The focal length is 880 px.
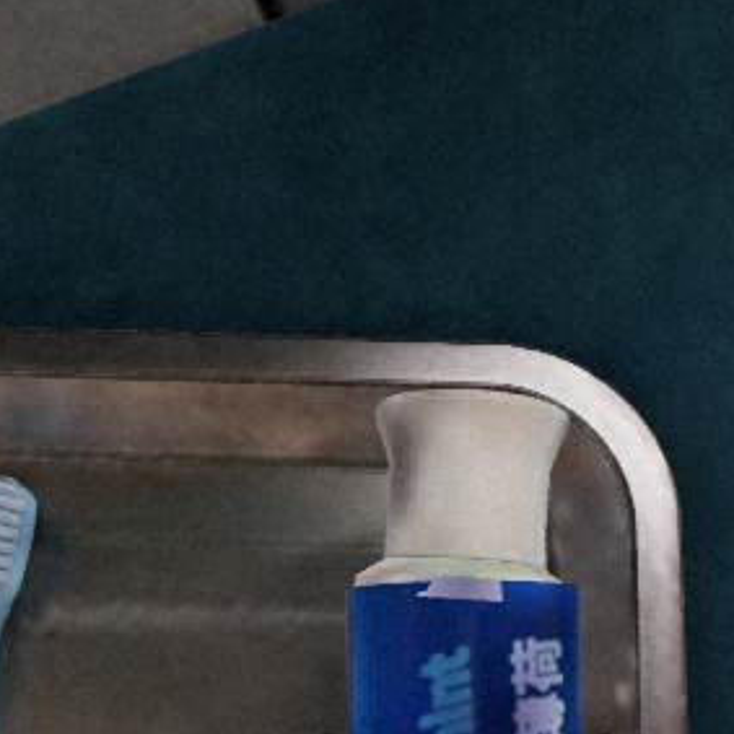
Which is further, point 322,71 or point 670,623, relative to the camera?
point 322,71

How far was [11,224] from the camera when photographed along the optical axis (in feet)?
0.699

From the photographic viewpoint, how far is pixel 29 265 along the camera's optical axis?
20.9cm

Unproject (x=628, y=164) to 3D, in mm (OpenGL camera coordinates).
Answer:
(61, 45, -212)

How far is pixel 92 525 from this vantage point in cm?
18.7

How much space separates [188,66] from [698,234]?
12.4 centimetres

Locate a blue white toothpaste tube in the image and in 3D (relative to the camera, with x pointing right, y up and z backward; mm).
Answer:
[460, 696], at (13, -45, -114)

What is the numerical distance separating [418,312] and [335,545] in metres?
0.056

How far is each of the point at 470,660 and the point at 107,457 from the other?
0.104 m

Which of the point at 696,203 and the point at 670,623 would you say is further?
the point at 696,203

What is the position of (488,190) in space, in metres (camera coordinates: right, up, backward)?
(0.028, 0.038, -0.212)

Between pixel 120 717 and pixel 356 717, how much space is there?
0.236 ft

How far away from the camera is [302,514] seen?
0.185m

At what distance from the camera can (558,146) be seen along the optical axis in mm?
215

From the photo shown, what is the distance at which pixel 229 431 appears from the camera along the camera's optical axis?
0.186 m

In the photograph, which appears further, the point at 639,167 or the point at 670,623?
the point at 639,167

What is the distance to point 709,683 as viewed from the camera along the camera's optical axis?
17.0 cm

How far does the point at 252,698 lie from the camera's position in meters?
0.172
